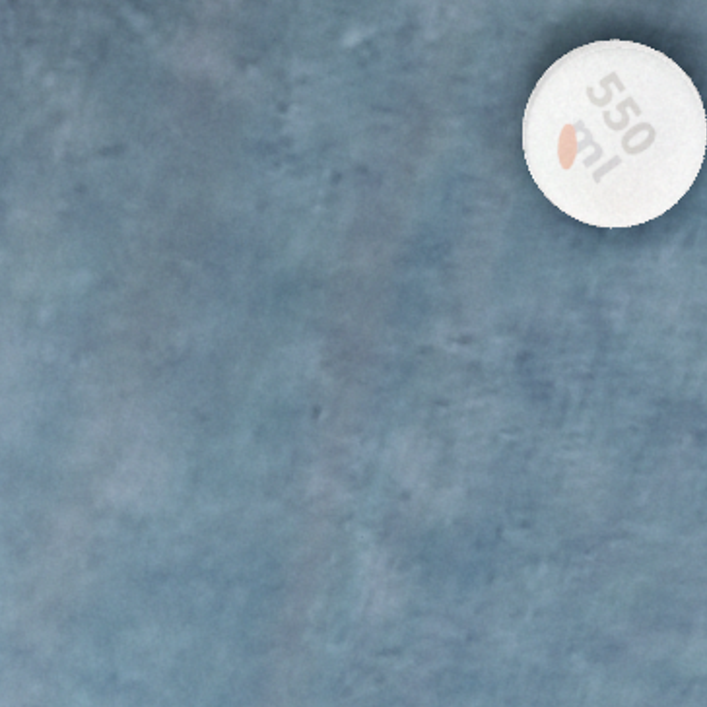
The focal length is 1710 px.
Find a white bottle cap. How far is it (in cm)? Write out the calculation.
Location: (626, 100)
Edges: (614, 40), (614, 226)
Apparent size = 226 - 40 = 186 px
Real size ≈ 3.2 cm
Distance from the camera = focal length × real size / apparent size = 1710 × 3.2 / 186 = 29.4 cm
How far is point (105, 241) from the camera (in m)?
0.316
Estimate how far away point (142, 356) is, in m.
0.322
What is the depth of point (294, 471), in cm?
32.8
